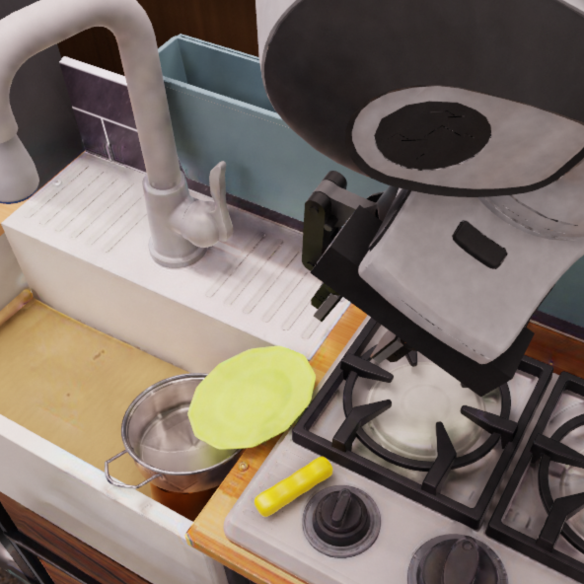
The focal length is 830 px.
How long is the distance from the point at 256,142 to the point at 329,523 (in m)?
0.272

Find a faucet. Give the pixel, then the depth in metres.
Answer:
[3,163], 0.530 metres

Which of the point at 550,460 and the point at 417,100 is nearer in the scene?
the point at 417,100

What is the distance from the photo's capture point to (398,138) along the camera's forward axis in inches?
9.28

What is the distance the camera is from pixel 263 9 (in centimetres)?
23.5

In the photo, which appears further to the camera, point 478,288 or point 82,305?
point 82,305

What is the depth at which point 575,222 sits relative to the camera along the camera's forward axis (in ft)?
1.006

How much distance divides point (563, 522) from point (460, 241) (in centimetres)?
26.1

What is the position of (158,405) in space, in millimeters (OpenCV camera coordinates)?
(-103, 88, 641)

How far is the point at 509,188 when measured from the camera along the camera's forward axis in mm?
260

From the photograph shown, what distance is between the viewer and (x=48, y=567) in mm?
967

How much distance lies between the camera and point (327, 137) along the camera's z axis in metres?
0.242

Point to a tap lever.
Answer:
(211, 230)

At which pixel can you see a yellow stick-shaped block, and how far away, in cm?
(319,467), 53.3 cm

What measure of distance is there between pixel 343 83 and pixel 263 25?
31 millimetres

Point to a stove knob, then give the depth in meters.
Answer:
(346,518), 0.506 meters

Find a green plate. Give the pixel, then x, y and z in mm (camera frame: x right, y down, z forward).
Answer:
(233, 418), at (-42, 91, 596)

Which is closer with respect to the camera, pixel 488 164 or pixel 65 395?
pixel 488 164

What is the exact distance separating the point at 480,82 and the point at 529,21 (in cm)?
1.9

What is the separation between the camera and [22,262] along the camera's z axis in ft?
2.563

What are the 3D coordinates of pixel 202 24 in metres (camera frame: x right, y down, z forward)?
(-0.086, -0.260, 0.816)

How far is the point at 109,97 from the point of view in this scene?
73.4 centimetres
